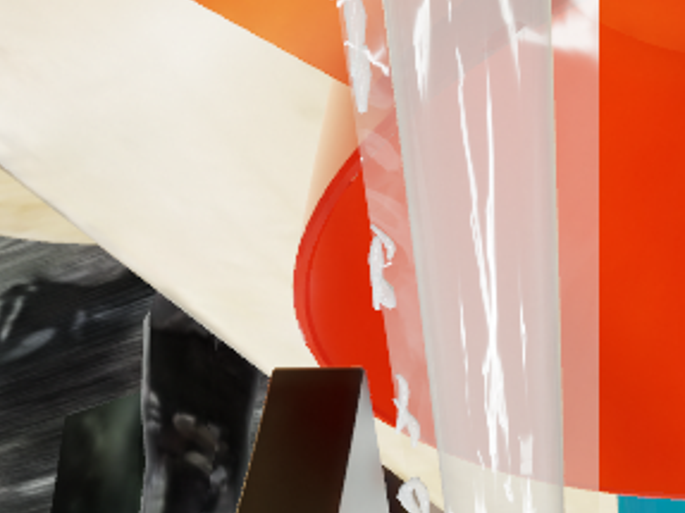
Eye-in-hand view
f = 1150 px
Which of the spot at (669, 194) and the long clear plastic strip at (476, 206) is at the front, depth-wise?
The long clear plastic strip at (476, 206)
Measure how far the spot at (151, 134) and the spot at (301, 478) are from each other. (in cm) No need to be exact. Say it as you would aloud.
Seventeen centimetres
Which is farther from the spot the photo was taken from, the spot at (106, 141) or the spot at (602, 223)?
The spot at (106, 141)
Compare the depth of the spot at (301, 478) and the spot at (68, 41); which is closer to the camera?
The spot at (301, 478)
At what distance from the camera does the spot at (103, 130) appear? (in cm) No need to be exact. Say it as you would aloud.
Twenty-five centimetres
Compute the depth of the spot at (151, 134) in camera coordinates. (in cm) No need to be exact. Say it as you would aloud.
Twenty-five centimetres
